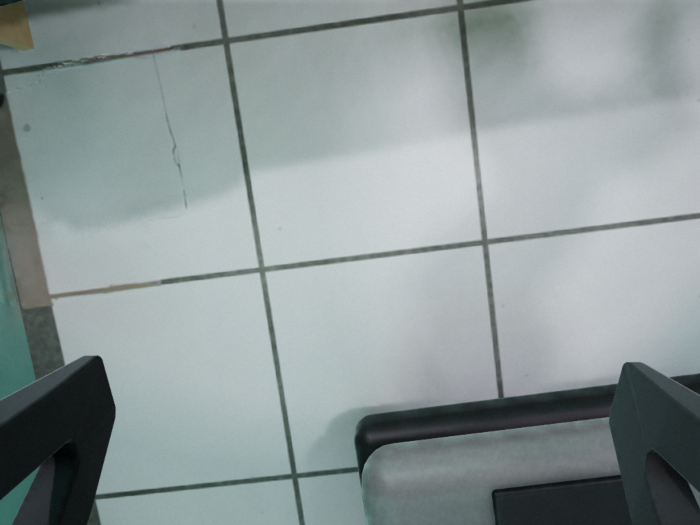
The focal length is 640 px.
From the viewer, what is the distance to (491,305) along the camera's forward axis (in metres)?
0.837

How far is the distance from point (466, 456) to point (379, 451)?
0.099 meters

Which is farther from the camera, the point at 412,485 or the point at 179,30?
the point at 179,30

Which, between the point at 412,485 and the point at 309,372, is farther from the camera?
the point at 309,372

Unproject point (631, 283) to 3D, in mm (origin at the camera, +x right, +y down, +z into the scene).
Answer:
(363, 27, 826)

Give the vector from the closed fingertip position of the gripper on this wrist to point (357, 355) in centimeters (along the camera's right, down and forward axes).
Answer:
(0.8, 10.2, 74.0)

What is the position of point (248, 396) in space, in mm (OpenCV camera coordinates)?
(-137, 181, 867)

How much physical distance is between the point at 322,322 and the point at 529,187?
1.045 ft

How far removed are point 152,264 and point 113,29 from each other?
29.9 cm

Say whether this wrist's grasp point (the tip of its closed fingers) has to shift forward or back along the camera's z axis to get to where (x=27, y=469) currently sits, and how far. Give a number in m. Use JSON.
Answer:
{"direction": "back", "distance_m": 0.025}

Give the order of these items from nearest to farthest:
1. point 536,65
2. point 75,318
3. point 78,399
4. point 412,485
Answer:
1. point 78,399
2. point 412,485
3. point 536,65
4. point 75,318

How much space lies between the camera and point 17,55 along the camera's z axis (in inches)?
31.80

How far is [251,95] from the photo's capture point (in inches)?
31.73

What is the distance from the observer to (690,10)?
2.537 feet

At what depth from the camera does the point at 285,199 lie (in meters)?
0.825

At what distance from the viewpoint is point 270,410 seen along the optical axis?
2.852 feet

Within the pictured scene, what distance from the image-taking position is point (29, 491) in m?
0.100

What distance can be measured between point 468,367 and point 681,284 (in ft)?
0.957

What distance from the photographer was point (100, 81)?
0.809 meters

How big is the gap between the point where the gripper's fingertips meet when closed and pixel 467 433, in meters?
0.679

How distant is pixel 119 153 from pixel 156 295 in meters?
0.190

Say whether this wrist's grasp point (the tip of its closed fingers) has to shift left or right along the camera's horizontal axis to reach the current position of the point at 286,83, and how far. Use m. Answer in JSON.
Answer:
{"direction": "left", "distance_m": 0.082}

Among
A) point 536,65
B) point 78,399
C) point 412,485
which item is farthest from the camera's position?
point 536,65

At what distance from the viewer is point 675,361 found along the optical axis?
0.840m

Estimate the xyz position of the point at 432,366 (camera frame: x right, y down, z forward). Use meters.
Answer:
(0.109, 0.139, 0.852)

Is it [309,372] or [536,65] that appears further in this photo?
[309,372]

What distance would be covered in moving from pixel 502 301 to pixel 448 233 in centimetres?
11.5
